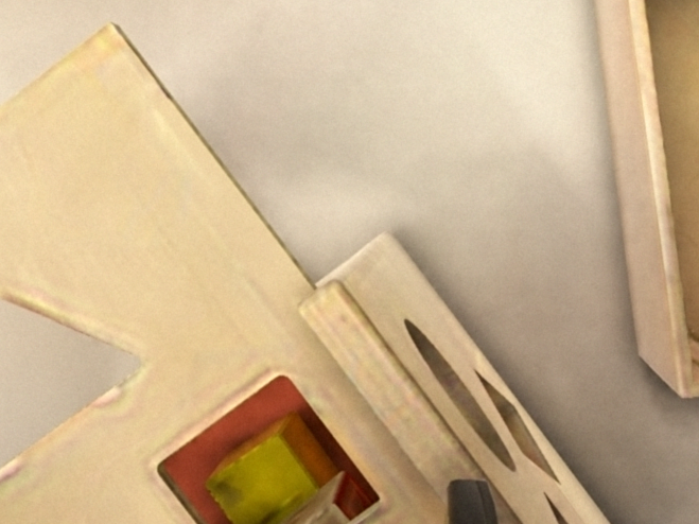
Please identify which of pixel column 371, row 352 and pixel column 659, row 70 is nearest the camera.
Pixel column 371, row 352.

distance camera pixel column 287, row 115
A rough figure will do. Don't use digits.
Thirty-two centimetres.

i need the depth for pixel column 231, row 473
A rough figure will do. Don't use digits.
Twenty-nine centimetres.

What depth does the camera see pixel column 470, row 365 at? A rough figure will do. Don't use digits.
Twenty-seven centimetres.

